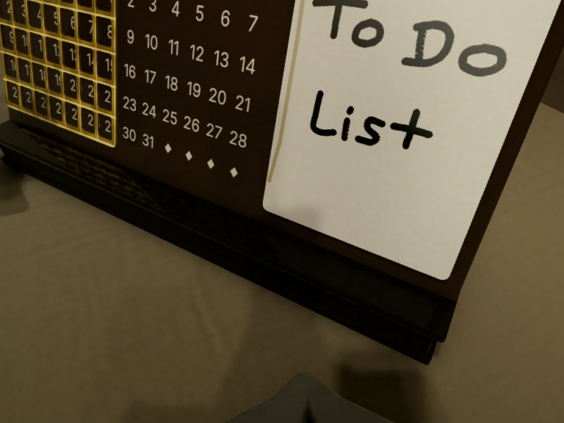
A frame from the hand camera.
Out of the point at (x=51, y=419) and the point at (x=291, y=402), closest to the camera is the point at (x=291, y=402).
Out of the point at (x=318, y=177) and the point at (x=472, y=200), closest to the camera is the point at (x=472, y=200).
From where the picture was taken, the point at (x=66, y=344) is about 0.152 metres away.
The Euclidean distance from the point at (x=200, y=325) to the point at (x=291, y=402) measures 0.089 metres.
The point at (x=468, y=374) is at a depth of 0.137 metres.
